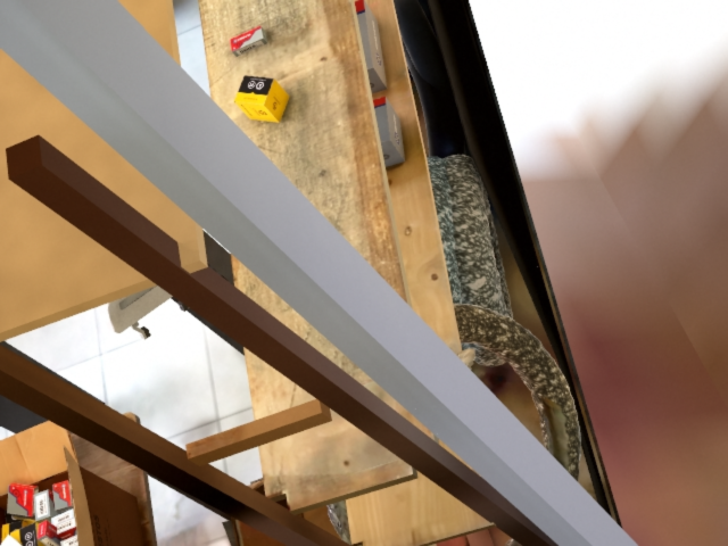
[INFO] the small red grey box at (238, 44) camera range: 3.2 m.
[INFO] distance from camera to the silver wrapped tyre at (510, 333): 3.5 m.
[INFO] range to the spot at (405, 139): 3.5 m.
[INFO] the spot at (321, 489) distance to camera: 2.7 m.
[INFO] the spot at (430, 247) range from camera: 3.3 m.
[INFO] measured depth of the spot at (437, 511): 3.0 m.
